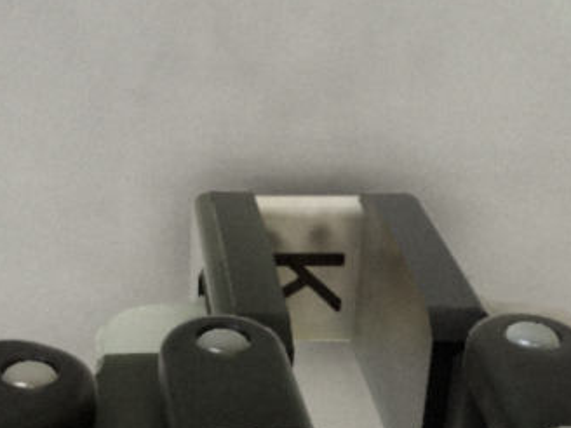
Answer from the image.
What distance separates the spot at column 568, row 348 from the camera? 12.8 cm.
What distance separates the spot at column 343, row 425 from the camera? 19.7 cm.
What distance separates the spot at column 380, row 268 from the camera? 16.2 cm.
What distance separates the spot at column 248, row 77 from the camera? 17.4 cm.
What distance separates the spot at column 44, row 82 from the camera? 17.0 cm.
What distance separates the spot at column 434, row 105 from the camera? 17.9 cm.
